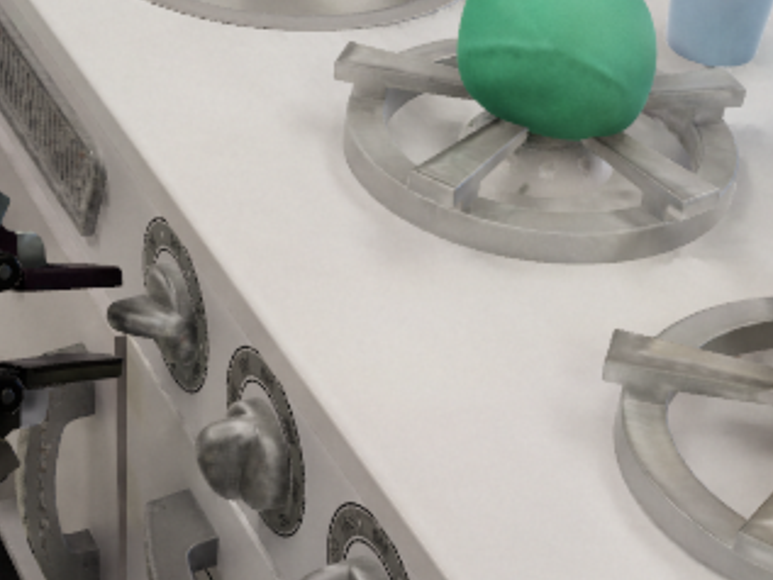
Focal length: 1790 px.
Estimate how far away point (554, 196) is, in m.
0.583
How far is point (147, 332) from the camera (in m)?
0.577
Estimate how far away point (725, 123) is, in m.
0.614
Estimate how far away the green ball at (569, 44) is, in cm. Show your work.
Actual size ~ 6.3 cm
Edges: (461, 17), (655, 66)
Size in the image = sqrt((655 - 461)**2 + (66 - 17)**2) = 200 px
Depth = focal length * actual size / size in the image = 1790 * 6.3 / 200 = 56.4 cm
